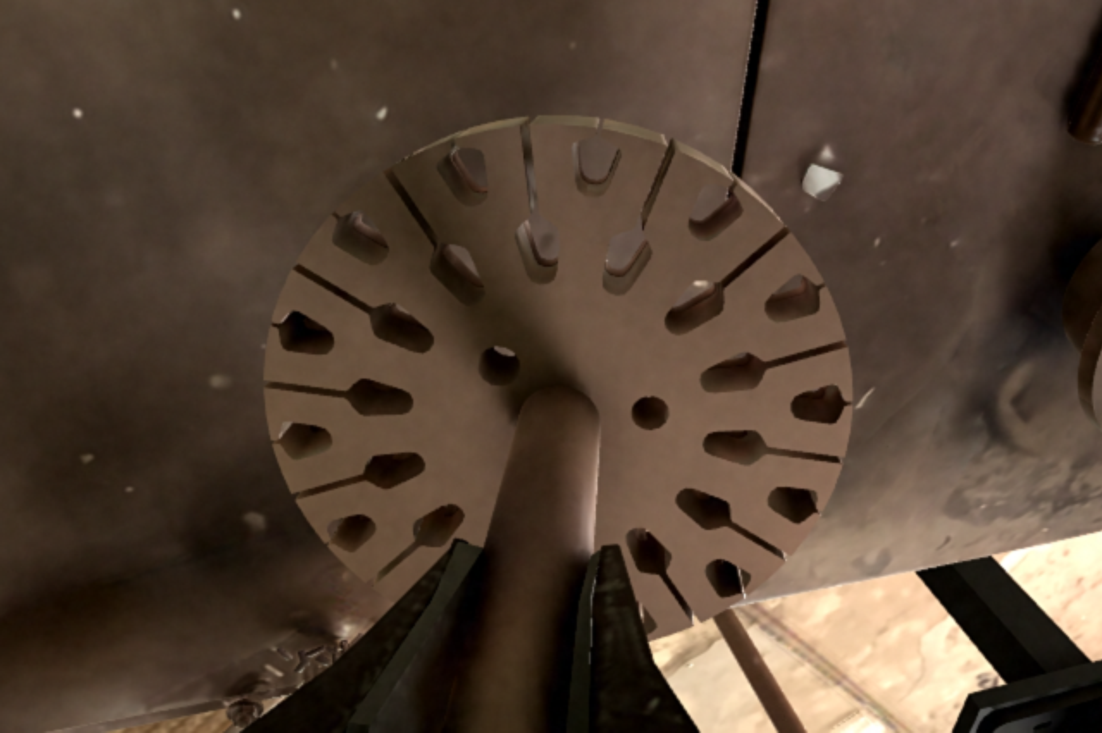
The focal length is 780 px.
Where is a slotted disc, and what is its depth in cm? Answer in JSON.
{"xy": [560, 441], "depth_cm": 14.4}
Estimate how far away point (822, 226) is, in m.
0.297
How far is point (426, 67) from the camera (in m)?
0.228
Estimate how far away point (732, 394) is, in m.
0.167
